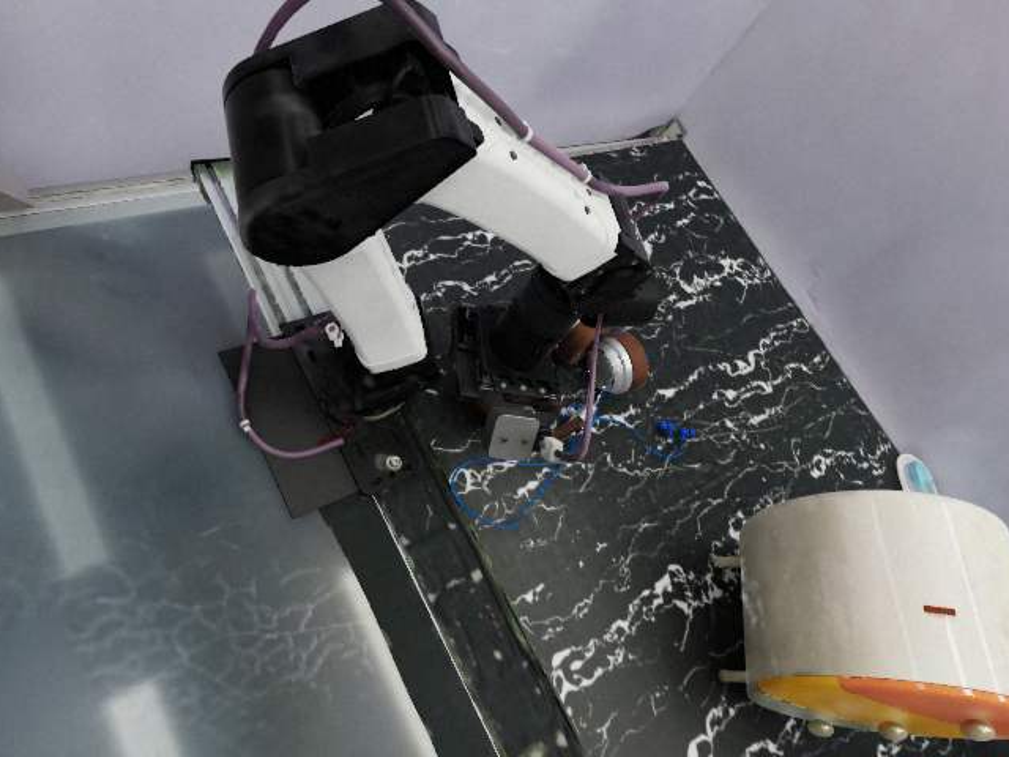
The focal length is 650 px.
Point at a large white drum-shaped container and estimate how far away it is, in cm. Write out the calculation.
Pixel: (842, 589)
Edge pixels: (889, 490), (889, 739)
Size in pixels = 739 - 490 = 249 px
Physical size ≈ 22.3 cm
Distance from the camera = focal length × physical size / size in pixels = 650 × 22.3 / 249 = 58.2 cm
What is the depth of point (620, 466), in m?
0.78
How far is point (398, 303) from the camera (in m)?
0.47
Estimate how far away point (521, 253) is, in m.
0.86
